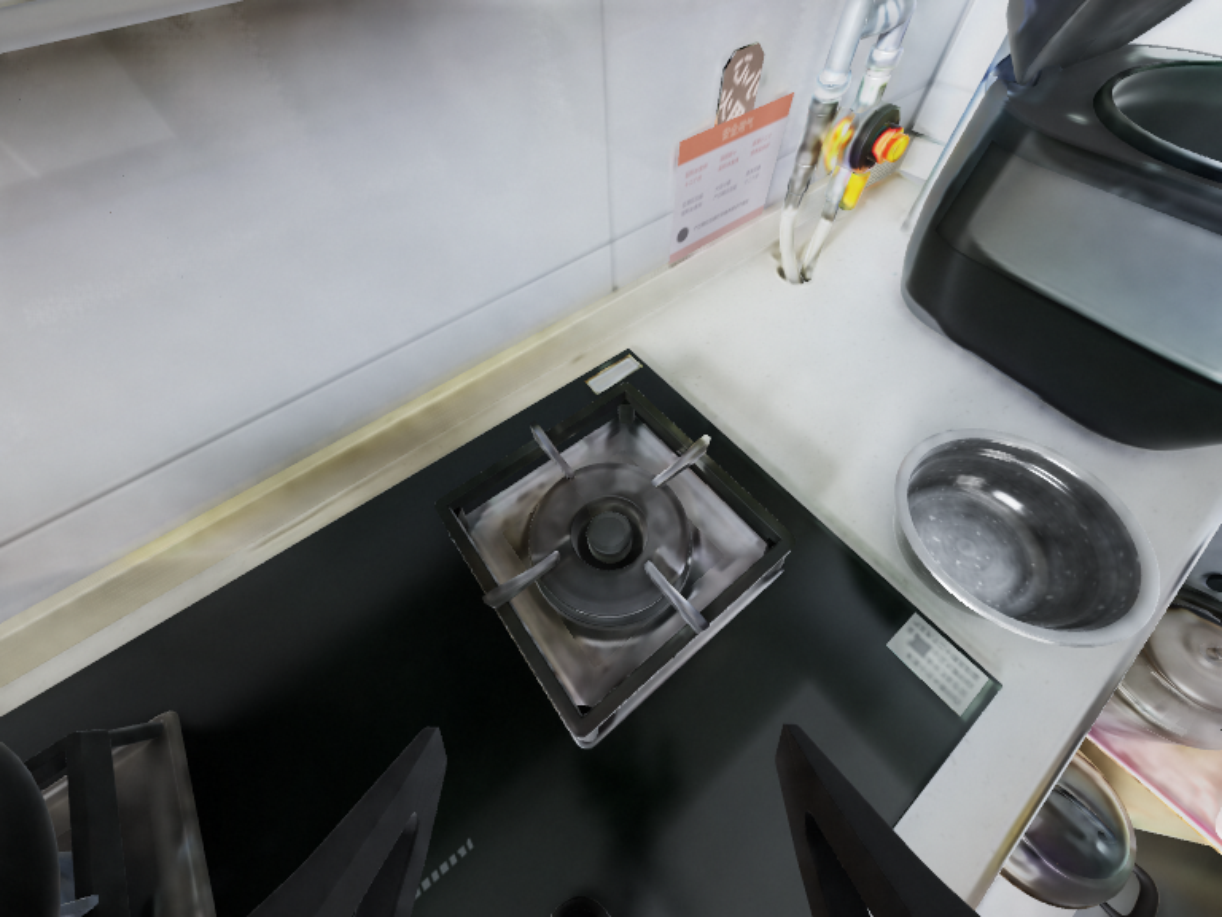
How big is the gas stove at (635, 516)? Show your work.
Physical size ~ 20.3 cm
Opposite edges: (507, 627), (707, 455)
Size in pixels = sqrt((707 - 507)**2 + (627 - 455)**2) = 264 px
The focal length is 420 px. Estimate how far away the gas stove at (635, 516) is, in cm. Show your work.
Distance = focal length * physical size / size in pixels = 420 * 20.3 / 264 = 32.3 cm
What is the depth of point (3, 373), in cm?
23.7
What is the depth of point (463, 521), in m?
0.37
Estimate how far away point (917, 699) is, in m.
0.31
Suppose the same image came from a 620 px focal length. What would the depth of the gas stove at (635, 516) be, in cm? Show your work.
Distance = focal length * physical size / size in pixels = 620 * 20.3 / 264 = 47.7 cm
